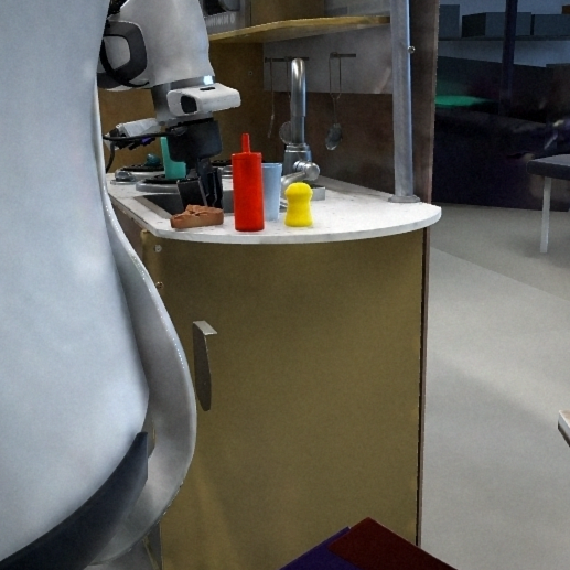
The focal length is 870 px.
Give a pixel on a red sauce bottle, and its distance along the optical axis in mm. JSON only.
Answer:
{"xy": [245, 183], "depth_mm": 985}

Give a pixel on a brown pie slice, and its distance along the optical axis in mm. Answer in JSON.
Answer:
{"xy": [193, 212], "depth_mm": 1048}

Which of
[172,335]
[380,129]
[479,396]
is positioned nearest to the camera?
[172,335]

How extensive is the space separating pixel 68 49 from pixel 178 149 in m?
0.559

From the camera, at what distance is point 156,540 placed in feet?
4.204

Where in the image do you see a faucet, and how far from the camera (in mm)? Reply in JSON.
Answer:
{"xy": [299, 125], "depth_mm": 1244}

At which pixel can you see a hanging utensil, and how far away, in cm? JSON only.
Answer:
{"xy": [335, 131], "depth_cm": 132.7}

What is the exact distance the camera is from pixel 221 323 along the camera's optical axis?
113.3cm

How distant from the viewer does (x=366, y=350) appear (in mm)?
1216

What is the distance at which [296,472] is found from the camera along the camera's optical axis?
1220 millimetres

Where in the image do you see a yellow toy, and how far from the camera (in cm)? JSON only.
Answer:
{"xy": [303, 194], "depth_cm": 101.1}

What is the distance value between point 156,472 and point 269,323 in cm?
45.7

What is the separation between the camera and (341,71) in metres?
1.362

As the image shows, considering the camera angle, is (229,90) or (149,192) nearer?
(229,90)

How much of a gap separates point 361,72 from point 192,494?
0.657 meters

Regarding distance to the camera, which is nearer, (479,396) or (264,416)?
(264,416)

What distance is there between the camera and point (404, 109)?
3.844ft

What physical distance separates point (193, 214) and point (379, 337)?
0.343 metres

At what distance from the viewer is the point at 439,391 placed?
2060 millimetres

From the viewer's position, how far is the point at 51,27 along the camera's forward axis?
56.0 centimetres

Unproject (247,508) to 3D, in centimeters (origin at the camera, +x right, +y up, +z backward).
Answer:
(-5.2, -31.3, -120.6)

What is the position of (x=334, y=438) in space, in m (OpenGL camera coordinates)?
(0.070, -0.217, -1.229)
